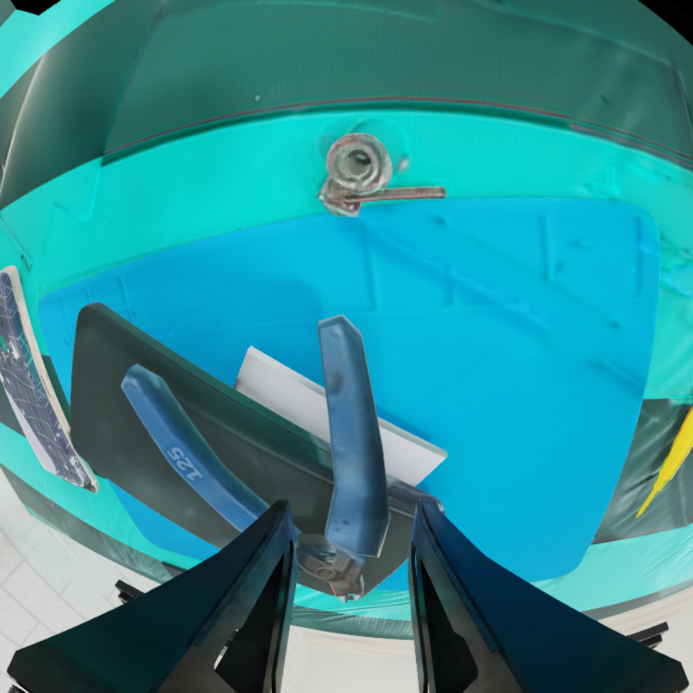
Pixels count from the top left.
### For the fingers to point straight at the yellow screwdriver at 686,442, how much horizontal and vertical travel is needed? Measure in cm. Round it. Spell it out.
Right fourteen centimetres; up one centimetre

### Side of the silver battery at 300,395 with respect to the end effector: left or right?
Left

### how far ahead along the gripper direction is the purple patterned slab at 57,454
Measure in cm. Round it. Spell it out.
Six centimetres

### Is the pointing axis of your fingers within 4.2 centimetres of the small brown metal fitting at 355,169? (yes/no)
No

